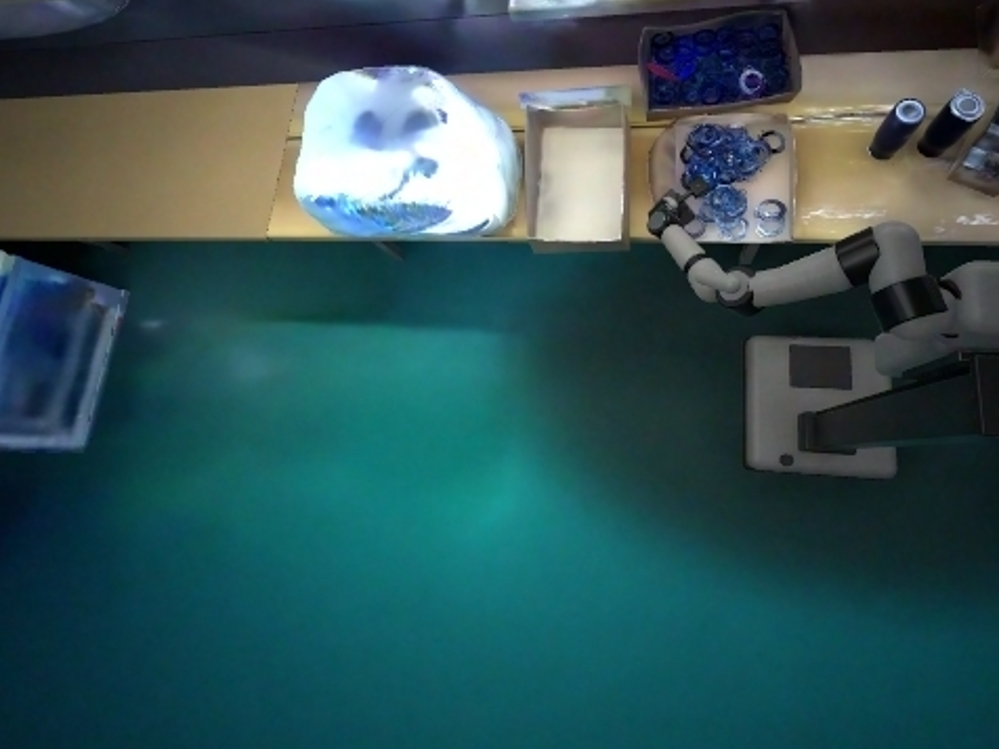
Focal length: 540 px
the dark blue round case at (895, 139) distance from viewpoint (cm) = 134
the empty cardboard box at (561, 187) width, estimated (cm) = 30
width of the white plastic sack at (391, 181) (cm) = 61
the empty cardboard box at (561, 187) observed depth (cm) = 159
